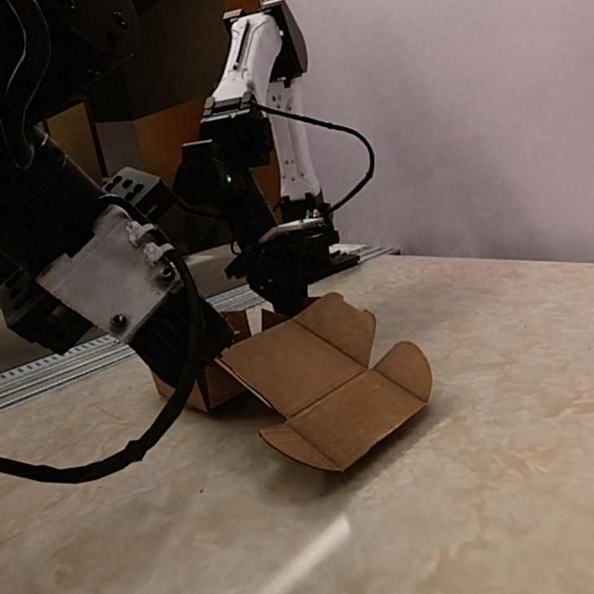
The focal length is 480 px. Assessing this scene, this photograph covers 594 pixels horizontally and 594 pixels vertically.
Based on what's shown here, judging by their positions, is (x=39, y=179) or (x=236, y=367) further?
(x=236, y=367)

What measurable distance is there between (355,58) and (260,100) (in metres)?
0.478

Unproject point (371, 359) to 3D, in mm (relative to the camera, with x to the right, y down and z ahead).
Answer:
(81, 69, 530)

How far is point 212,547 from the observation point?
0.300m

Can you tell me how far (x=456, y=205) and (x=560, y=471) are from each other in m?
0.702

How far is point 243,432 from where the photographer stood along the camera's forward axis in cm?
42.5

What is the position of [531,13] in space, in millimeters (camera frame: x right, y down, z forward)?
(366, -443, 761)

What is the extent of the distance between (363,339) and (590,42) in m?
0.621

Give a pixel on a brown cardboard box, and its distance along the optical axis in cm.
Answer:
(314,346), 45.4 cm

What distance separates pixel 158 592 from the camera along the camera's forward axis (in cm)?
27.3

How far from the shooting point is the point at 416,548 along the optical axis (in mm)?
276

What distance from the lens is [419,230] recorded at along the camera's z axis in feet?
3.332

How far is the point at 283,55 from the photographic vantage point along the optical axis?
750mm

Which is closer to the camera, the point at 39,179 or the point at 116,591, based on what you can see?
the point at 39,179

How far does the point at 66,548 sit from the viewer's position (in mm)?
319

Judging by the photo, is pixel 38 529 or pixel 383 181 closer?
pixel 38 529

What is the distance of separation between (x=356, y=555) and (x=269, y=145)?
1.540 feet

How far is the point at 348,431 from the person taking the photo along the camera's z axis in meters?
0.363
